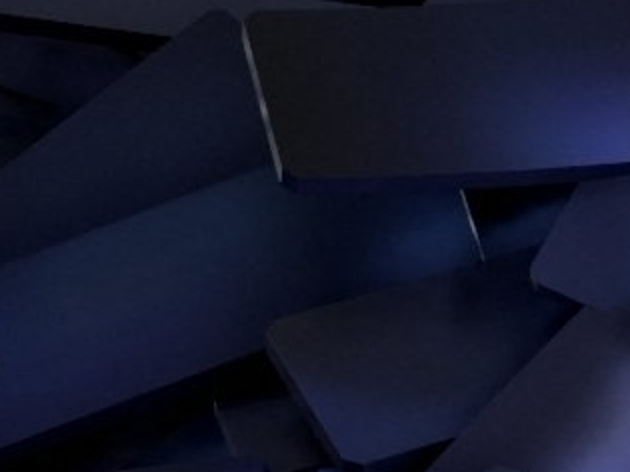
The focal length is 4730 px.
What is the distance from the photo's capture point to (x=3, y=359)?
40.6 cm

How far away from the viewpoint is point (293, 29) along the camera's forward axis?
39.0 centimetres

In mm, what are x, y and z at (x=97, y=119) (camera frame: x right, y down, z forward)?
(-20, -11, 434)

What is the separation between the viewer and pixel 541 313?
15.39 inches

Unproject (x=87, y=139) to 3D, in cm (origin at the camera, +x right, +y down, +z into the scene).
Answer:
(-2.1, -0.9, 43.2)

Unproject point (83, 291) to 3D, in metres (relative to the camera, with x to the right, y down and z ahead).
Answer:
(-0.020, 0.005, 0.408)

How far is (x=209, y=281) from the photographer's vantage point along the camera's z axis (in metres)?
0.404

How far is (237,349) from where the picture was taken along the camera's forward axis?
0.399 m

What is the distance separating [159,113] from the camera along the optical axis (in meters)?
0.432

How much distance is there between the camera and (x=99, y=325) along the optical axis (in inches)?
15.95

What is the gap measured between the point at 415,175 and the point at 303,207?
1.00 inches

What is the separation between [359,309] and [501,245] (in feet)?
0.075

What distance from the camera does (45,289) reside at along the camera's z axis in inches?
16.12

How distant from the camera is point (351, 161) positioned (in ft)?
1.255
